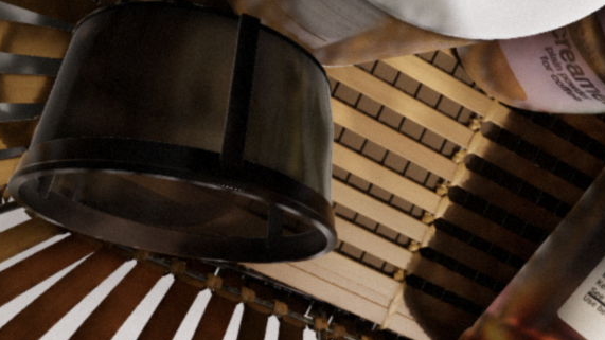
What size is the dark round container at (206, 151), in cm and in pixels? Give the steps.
Real size: about 7.5 cm
Edges: (46, 104), (332, 156)
Size in the image = sqrt((332 - 46)^2 + (156 - 104)^2) = 291 px
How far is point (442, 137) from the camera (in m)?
0.268
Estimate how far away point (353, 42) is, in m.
0.160
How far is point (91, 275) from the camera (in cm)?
21.9
